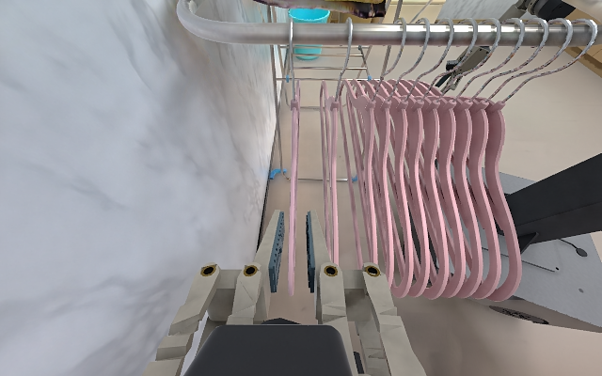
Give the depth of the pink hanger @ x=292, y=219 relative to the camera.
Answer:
About 8.1 inches
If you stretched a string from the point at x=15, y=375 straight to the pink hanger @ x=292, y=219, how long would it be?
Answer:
About 10.1 inches
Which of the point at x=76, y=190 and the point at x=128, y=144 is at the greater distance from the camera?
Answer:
The point at x=128, y=144
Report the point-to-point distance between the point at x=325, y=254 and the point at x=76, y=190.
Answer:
About 10.0 inches
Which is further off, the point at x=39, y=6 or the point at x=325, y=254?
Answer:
The point at x=39, y=6
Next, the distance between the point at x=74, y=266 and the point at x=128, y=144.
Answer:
About 5.7 inches
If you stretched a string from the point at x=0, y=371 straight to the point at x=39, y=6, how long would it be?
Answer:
About 11.6 inches
